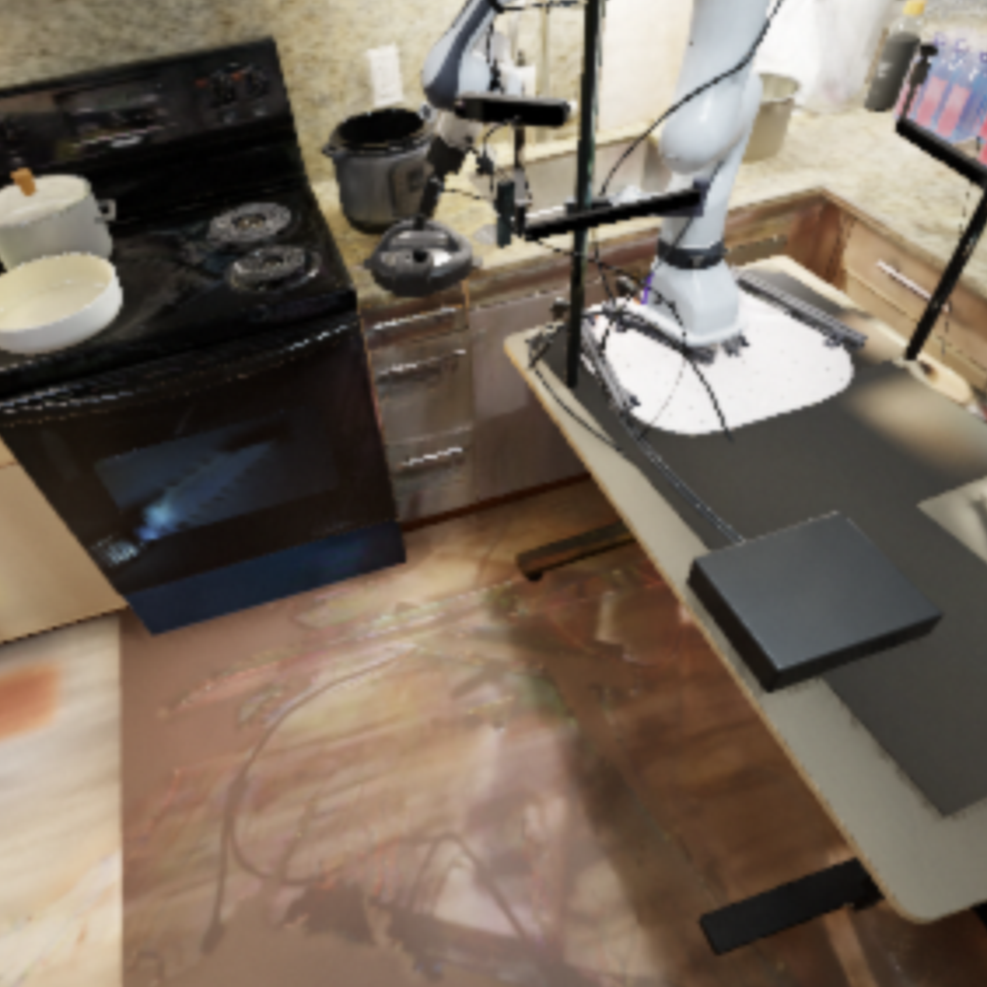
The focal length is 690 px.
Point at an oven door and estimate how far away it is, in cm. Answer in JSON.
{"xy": [253, 404], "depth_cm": 148.5}
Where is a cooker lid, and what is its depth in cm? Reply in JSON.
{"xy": [404, 271], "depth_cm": 140.3}
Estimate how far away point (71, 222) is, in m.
1.415
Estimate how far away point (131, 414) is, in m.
1.421
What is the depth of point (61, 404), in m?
1.333
